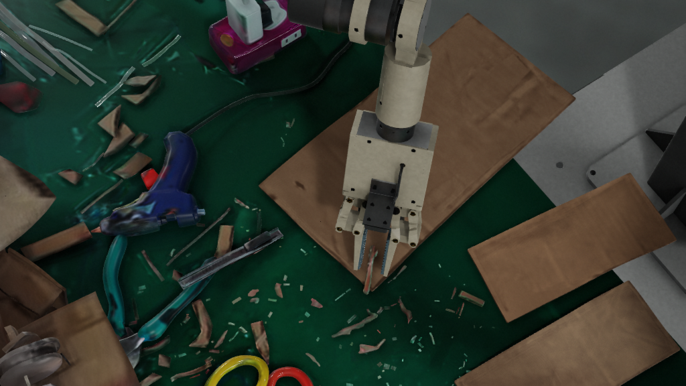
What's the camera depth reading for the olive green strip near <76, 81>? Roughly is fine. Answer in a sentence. The depth of the olive green strip near <76, 81> is 4 ft.
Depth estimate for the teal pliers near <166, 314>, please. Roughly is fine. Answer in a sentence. The camera sees the teal pliers near <166, 314> at a depth of 4 ft.
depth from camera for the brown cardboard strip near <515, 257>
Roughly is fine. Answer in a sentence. The brown cardboard strip near <515, 257> sits 4 ft from the camera.
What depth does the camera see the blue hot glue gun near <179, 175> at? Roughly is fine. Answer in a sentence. The distance between the lens and the blue hot glue gun near <179, 175> is 4 ft.
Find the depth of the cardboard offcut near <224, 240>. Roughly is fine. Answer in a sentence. The image puts the cardboard offcut near <224, 240> at a depth of 4 ft.
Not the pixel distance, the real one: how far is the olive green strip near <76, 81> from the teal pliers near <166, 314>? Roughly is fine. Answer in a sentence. The vector from the olive green strip near <76, 81> to the teal pliers near <166, 314> has a length of 1 ft.
